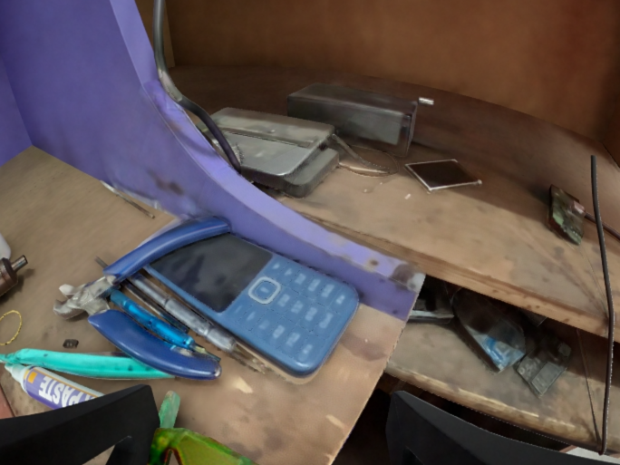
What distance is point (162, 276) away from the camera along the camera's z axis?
0.551ft

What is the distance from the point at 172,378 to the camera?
137mm

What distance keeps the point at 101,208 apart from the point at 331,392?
23.4 centimetres

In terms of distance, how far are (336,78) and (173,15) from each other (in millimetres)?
491

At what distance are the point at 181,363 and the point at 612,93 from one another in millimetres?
658

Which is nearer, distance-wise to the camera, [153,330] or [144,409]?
[144,409]

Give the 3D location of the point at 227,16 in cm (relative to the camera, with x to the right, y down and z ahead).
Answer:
(-17.9, -47.9, 58.7)

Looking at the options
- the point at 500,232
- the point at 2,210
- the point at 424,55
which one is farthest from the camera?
the point at 424,55

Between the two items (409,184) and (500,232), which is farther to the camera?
(409,184)

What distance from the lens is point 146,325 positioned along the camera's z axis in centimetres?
15.1

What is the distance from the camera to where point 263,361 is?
0.142 metres

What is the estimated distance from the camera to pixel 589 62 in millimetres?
326

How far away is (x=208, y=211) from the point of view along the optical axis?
19.6cm

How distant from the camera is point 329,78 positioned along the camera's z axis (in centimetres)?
52.5

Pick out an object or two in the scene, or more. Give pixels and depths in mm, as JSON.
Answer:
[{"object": "blue screwdriver", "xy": [135, 311], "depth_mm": 155}, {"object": "blue feature phone", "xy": [254, 297], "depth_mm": 158}, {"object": "blue pliers", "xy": [92, 294], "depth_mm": 157}]

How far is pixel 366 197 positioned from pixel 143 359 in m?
0.187

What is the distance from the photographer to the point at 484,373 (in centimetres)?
20.9

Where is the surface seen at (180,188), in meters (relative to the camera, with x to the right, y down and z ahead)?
(-0.084, -0.029, 0.196)
